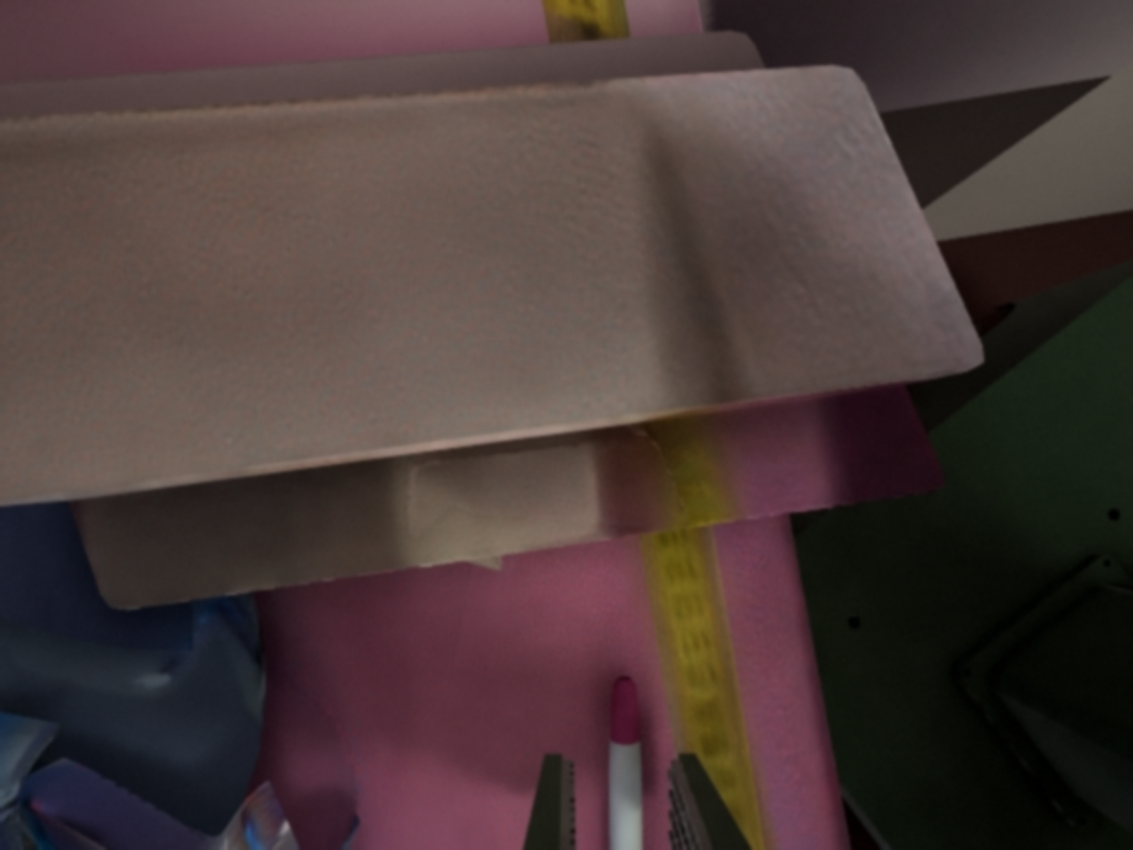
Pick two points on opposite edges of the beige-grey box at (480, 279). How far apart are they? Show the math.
Physical size ~ 13.2 cm
Edge pixels: (464, 49), (501, 555)
Size in pixels = sqrt((501 - 464)**2 + (555 - 49)**2) = 507 px
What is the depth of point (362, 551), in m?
0.167
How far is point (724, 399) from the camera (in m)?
0.134
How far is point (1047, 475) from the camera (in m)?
0.622
